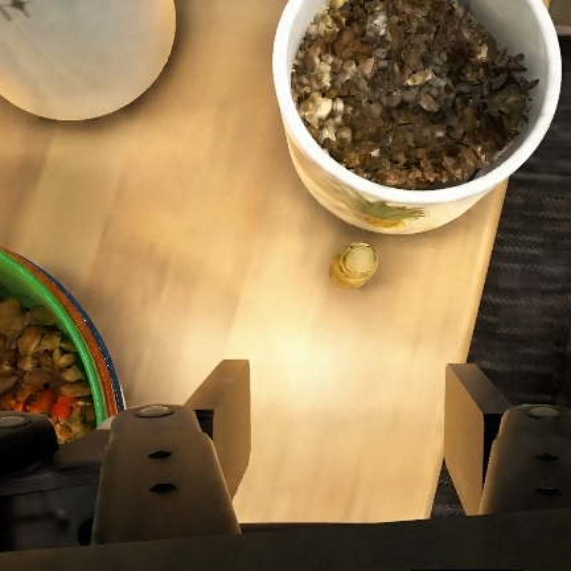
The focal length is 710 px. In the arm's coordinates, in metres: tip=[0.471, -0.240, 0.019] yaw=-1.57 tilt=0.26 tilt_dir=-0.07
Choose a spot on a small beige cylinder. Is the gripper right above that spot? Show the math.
Small beige cylinder: at (345, 262)
Where the gripper would land: (339, 401)
Gap right in the picture ≈ 0.002 m
Gap up in the picture ≈ 0.043 m
Picture right, in the arm's axes = (cos(yaw), sin(yaw)) = (cos(-1.57), sin(-1.57)) = (0.001, -1.000)
Picture up, in the arm's axes = (-sin(yaw), cos(yaw)) = (1.000, 0.001)
Move = gap right × picture right + gap up × picture up = 0.002 × (0.001, -1.000) + 0.043 × (1.000, 0.001) = (0.043, -0.002) m
Goal = tip + move = (0.471, -0.240) + (0.043, -0.002) = (0.514, -0.242) m
Distance to move = √(0.043² + (-0.002)²) = 0.043 m
Lined up (within 0.02 m)? 0.043 ≥ 0.02, so no
